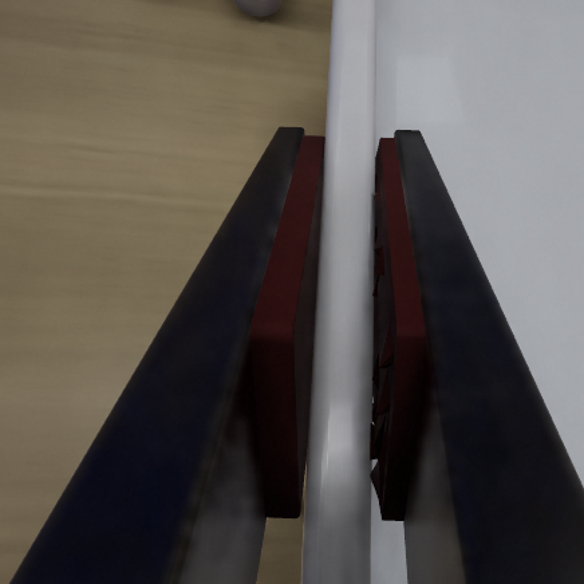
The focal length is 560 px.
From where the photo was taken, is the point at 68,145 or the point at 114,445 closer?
the point at 114,445

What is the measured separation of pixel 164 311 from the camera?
0.217 meters

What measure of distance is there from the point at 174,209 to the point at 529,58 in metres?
0.143

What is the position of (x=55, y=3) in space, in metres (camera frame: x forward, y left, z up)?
(0.256, 0.105, 0.130)

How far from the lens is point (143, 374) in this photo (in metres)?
0.035

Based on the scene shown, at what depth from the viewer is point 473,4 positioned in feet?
0.515

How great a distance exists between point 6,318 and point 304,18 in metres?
0.189

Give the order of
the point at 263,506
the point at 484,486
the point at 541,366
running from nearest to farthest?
the point at 484,486 → the point at 263,506 → the point at 541,366

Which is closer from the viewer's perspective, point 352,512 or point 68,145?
point 352,512

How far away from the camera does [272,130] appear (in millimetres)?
248

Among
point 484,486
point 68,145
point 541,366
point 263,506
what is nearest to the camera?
point 484,486

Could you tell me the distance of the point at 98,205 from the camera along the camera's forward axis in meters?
0.227

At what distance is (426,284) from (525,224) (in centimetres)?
10.3

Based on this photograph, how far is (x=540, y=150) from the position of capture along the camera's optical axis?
14.0 centimetres

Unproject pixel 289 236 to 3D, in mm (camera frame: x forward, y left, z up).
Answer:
(50, 0, 5)

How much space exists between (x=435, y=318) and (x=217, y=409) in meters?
0.016

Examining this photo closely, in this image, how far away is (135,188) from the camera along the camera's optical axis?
232mm

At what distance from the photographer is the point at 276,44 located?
0.867ft

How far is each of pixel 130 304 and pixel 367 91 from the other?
16.5 cm

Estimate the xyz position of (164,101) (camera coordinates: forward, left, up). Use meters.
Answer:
(0.247, 0.055, 0.083)

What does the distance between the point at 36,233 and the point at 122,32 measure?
0.102 m

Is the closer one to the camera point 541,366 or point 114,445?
point 114,445

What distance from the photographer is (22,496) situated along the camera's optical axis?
0.193 m
